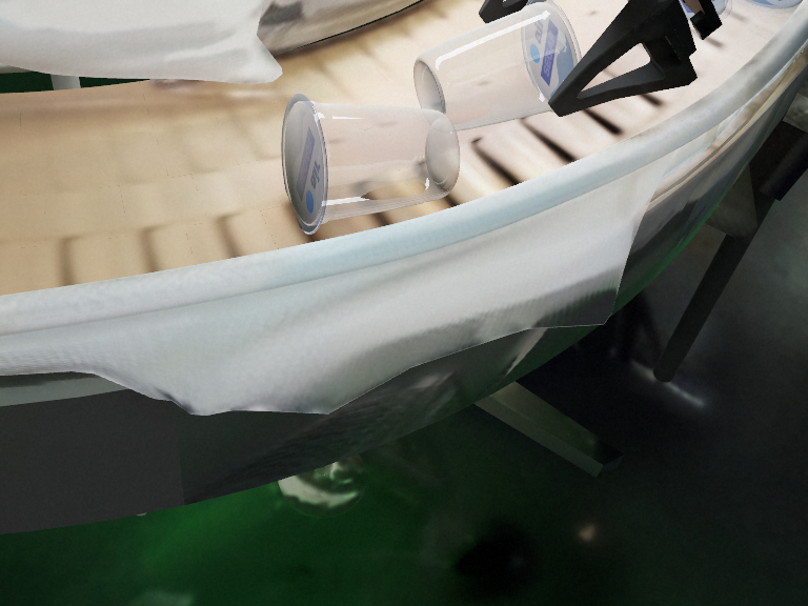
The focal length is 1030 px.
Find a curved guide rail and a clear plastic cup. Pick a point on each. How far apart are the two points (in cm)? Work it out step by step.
Curved guide rail: at (531, 195), depth ≈ 52.1 cm
Clear plastic cup: at (377, 162), depth ≈ 53.1 cm
Offset in the image plane ≈ 8.0 cm
Depth offset = 53.1 - 52.1 = 1.0 cm
Straight-line distance = √(offset in the image plane² + depth offset²) = √(8.0² + 1.0²) = 8.1 cm
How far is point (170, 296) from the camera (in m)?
0.458
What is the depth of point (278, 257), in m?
0.473
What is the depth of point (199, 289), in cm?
46.1
